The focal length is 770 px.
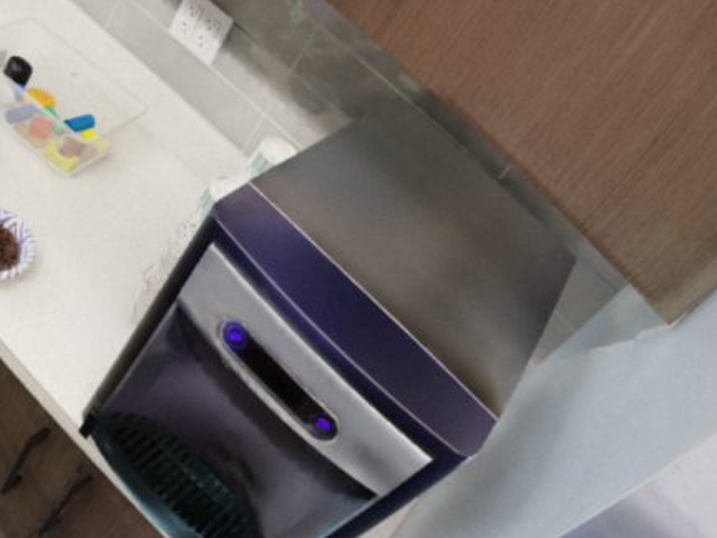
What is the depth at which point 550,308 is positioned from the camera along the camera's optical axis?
1.033 m

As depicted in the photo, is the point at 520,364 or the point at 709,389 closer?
the point at 709,389

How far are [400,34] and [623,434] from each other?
501 millimetres

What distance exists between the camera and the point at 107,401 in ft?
3.193

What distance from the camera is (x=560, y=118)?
0.831 m

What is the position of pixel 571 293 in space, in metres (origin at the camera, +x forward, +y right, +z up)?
(1.285, 0.363, -0.043)

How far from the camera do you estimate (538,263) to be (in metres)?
1.096

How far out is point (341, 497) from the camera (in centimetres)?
89.6

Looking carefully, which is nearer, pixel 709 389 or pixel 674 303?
pixel 709 389

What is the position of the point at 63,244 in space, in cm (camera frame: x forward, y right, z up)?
(120.9, -48.4, 3.8)

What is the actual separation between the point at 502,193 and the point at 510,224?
0.074 meters

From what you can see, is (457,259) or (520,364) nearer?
(520,364)

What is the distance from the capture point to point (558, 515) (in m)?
0.713

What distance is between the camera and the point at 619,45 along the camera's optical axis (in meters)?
0.770

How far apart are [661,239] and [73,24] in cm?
124.9

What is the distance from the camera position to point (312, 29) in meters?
1.298

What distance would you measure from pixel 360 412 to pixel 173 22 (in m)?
0.960
